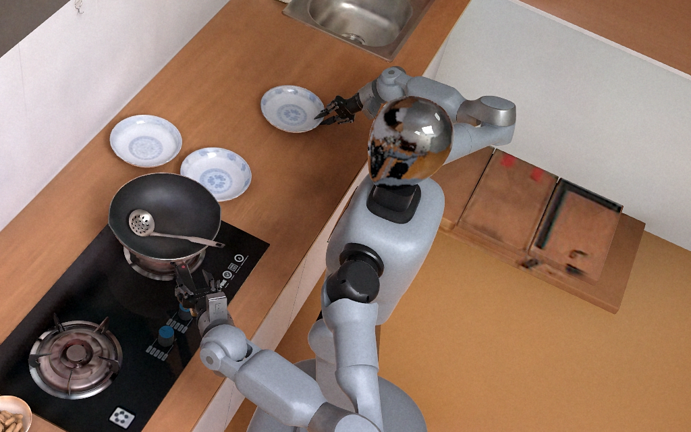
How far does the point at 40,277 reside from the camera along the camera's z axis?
2.35m

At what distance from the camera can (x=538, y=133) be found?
13.122 feet

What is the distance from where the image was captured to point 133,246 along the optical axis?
2367mm

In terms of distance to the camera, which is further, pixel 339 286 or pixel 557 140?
pixel 557 140

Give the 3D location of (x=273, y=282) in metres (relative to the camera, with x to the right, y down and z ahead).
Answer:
(-0.193, 0.178, 2.482)

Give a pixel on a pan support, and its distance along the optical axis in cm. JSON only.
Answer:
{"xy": [32, 363], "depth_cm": 216.1}

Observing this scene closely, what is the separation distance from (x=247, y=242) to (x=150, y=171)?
14.47 inches

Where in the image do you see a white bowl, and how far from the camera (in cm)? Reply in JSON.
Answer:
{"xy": [9, 401], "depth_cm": 207.4}

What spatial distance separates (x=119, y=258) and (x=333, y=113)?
2.869ft

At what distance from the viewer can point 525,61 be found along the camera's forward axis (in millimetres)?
3789

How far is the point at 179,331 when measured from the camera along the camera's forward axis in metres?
2.32

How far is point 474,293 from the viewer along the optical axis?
370.3 cm

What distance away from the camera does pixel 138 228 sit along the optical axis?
2.42 meters

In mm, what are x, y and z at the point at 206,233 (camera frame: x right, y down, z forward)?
(-366, 47, 2430)

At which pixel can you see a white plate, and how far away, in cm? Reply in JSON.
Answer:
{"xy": [282, 113], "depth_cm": 288.7}

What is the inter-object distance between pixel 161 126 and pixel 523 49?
5.496 ft

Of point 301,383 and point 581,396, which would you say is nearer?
point 301,383

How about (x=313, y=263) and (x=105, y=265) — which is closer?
(x=105, y=265)

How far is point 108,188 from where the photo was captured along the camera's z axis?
2.58 metres

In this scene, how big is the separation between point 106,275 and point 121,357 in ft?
0.82

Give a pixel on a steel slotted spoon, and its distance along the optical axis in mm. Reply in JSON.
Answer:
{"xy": [151, 225], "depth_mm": 2436}
